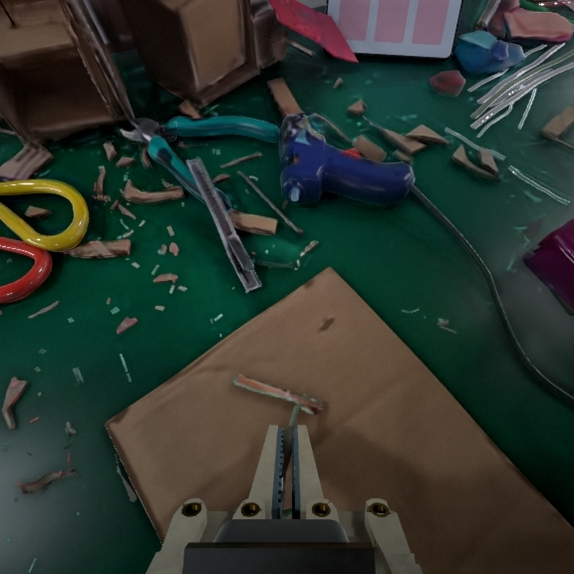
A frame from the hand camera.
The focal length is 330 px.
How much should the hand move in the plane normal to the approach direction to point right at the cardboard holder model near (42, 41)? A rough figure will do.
8 in to the left, then 11 in up

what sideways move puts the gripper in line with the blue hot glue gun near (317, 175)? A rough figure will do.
1 in to the right

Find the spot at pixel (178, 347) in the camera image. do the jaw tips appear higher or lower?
lower

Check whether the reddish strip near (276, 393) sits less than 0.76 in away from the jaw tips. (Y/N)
N

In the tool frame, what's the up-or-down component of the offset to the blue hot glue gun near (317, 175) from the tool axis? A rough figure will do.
6 in up

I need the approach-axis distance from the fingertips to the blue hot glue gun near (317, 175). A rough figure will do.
5 in

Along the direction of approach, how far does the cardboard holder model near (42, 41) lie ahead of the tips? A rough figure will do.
5 in

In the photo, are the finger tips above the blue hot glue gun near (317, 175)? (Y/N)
N

